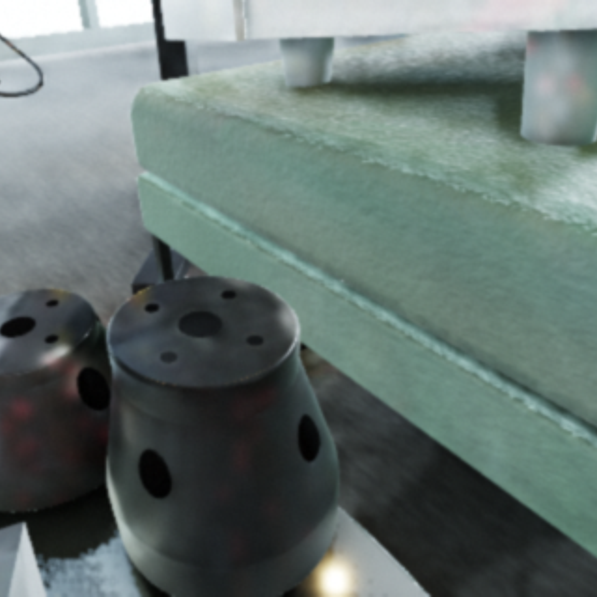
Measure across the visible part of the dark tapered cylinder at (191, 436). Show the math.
Actual size: about 6.8 cm
Edges: (108, 436), (332, 436)
Size in the image = 332 - 108 = 224 px
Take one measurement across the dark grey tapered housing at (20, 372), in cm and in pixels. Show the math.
Actual size: about 8.3 cm
Edges: (20, 291), (20, 510)
Size in the image = 510 - 291 = 219 px
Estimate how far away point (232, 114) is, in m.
0.395
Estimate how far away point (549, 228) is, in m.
0.227
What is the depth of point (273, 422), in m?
0.145
